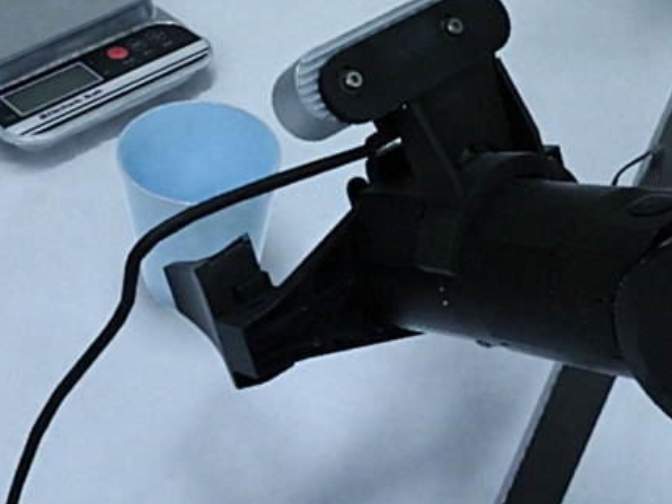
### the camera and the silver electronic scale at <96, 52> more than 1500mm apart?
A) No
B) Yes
A

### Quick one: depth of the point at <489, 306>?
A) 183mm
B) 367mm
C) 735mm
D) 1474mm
B

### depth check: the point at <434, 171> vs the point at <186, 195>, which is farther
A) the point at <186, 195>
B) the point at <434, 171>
A

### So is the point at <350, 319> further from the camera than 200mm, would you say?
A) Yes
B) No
A

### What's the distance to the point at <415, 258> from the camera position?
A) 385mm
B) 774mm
A

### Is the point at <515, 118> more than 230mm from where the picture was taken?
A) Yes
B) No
A

